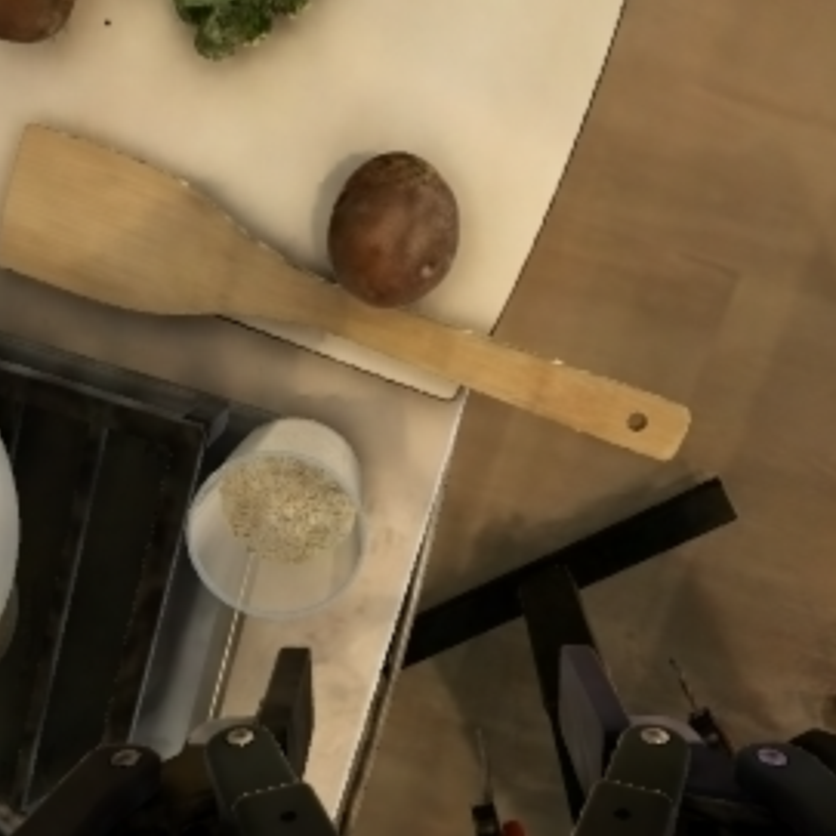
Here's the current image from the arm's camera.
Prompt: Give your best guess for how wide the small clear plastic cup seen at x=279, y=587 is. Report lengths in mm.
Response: I'd say 73 mm.

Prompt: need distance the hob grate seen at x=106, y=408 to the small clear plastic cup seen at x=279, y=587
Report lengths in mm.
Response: Roughly 100 mm in a straight line.

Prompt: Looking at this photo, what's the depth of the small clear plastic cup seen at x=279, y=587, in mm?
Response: Close to 354 mm.

